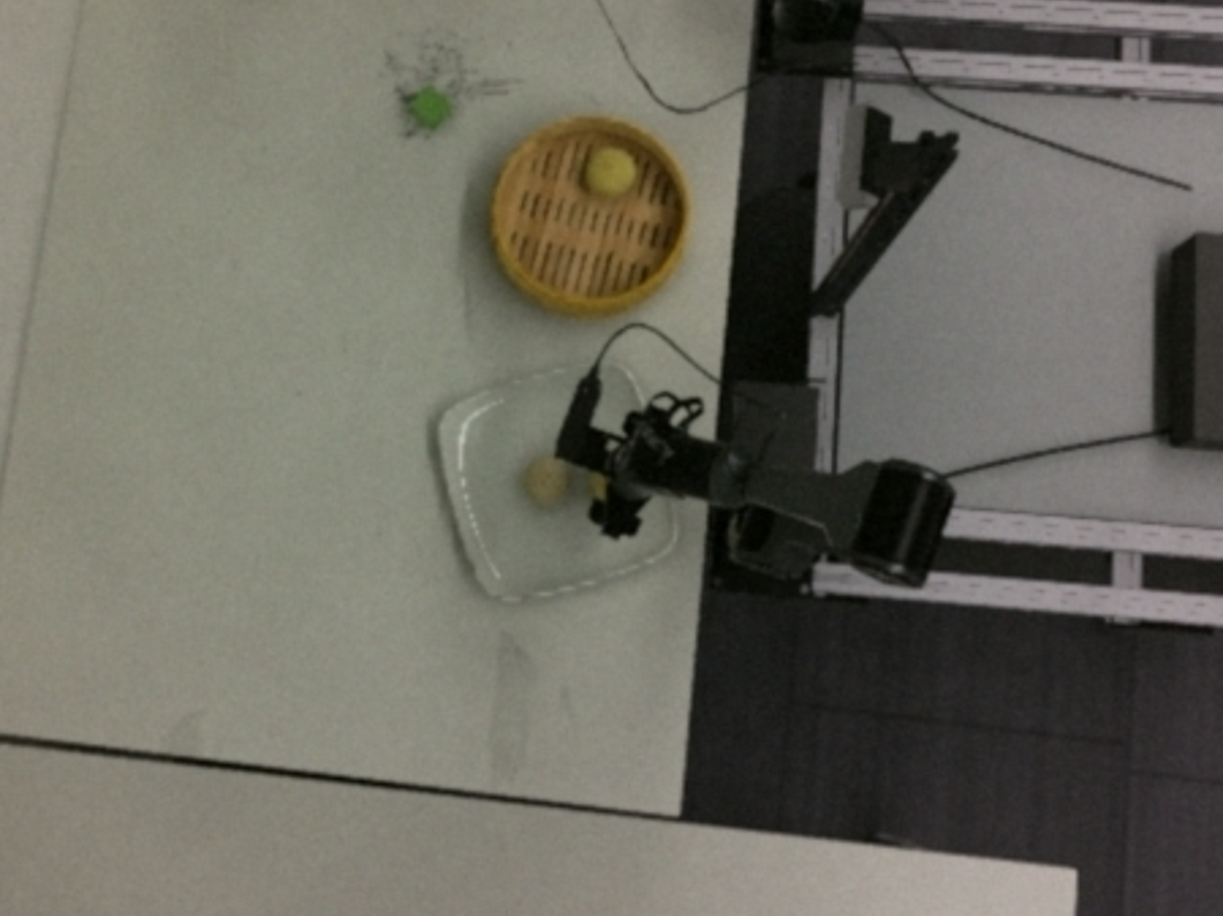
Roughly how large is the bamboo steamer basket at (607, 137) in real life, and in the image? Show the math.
True size ≈ 22.6 cm
Edge pixels: (591, 117), (591, 318)
Size in the image = 318 - 117 = 201 px
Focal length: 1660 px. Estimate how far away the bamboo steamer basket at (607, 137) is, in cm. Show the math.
Distance = focal length * true size / size in the image = 1660 * 22.6 / 201 = 186.6 cm
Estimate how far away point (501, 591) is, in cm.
179.2
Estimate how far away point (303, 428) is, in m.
1.864
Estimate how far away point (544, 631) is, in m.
1.805
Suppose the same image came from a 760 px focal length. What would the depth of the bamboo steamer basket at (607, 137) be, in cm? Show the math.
Distance = focal length * true size / size in the image = 760 * 22.6 / 201 = 85.5 cm
